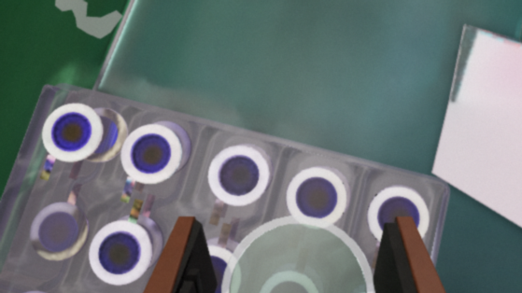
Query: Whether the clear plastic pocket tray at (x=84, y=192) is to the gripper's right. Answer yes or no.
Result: No
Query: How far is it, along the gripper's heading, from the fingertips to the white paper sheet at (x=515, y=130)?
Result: Approx. 17.9 cm
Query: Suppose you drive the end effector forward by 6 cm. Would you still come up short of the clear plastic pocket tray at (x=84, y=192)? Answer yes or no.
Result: Yes
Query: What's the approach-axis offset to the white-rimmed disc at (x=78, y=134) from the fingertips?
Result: Approx. 15.1 cm
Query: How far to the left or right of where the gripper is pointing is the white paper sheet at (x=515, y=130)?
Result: Right: 17.2 cm
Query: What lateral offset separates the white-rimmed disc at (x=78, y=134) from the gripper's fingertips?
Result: Left: 15.4 cm
